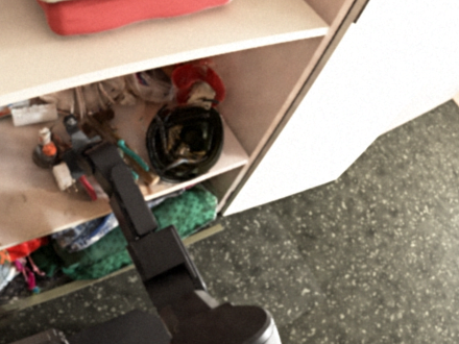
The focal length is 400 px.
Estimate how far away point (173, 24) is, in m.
0.630
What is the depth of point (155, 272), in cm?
72.7
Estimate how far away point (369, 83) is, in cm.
97.5
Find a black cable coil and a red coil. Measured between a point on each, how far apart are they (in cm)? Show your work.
Black cable coil: pixel (162, 148), depth ≈ 102.5 cm
Red coil: pixel (210, 76), depth ≈ 104.3 cm
Gap across the image ≈ 22.8 cm
Depth gap = 104.3 − 102.5 = 1.8 cm
Total distance = √(gap across the image² + depth gap²) = √(22.8² + 1.8²) = 22.9 cm
